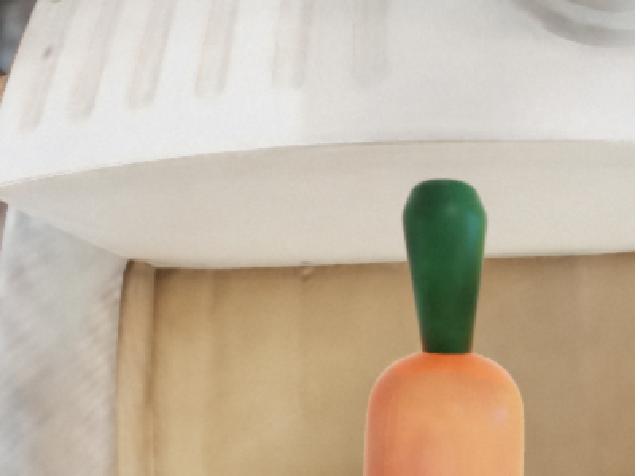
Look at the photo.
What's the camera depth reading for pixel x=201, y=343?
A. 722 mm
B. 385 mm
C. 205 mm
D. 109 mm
C
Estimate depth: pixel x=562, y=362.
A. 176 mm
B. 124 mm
A
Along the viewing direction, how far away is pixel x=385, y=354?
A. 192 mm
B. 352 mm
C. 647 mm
A
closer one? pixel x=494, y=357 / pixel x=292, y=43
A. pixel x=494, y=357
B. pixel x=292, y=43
B
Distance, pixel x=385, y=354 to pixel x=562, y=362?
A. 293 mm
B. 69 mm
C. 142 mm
B
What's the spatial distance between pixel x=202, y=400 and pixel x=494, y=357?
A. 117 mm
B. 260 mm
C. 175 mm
A
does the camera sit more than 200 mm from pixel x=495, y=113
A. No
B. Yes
A
